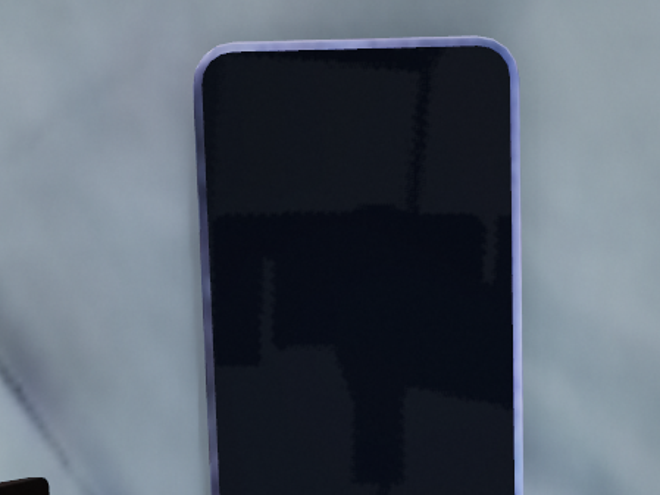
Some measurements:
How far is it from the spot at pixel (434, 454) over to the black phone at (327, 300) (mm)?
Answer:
46 mm
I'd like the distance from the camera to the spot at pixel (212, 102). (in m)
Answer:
0.143 m
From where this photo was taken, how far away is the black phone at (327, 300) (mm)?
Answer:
147 mm
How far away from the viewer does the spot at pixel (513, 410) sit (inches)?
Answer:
5.8 in
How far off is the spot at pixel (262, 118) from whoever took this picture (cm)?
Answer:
14.2 cm
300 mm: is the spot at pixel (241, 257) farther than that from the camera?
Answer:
no
